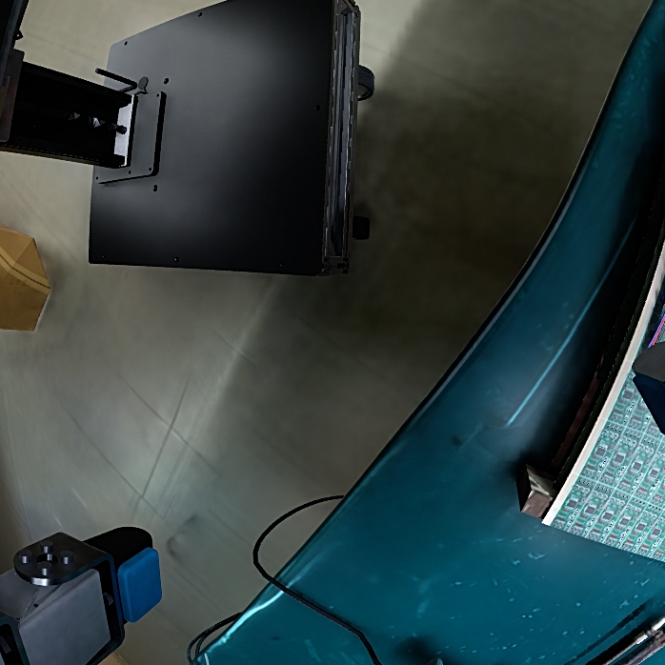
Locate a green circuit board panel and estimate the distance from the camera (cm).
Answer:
[622, 497], 18.5 cm

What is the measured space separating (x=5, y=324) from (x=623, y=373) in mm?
1931

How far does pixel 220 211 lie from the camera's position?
0.683 meters

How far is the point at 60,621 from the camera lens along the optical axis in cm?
7.4

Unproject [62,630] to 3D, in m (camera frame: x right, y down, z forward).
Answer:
(-0.065, 0.074, 0.074)

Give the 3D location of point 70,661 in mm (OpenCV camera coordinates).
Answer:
(-66, 86, 74)

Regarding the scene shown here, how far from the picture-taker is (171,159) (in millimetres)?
712

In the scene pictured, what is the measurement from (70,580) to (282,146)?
0.643m

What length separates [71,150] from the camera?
577 mm

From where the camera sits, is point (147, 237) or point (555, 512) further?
point (147, 237)

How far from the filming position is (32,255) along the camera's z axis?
1.253 meters

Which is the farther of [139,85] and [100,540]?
[139,85]

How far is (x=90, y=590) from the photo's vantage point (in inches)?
3.49

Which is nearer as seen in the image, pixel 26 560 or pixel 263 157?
pixel 26 560

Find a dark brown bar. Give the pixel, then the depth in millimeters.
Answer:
(540,481), 217 millimeters

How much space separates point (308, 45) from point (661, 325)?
0.642 m

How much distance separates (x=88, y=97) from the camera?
60.3cm

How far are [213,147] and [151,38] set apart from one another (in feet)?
1.116

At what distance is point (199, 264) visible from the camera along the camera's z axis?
71.5cm
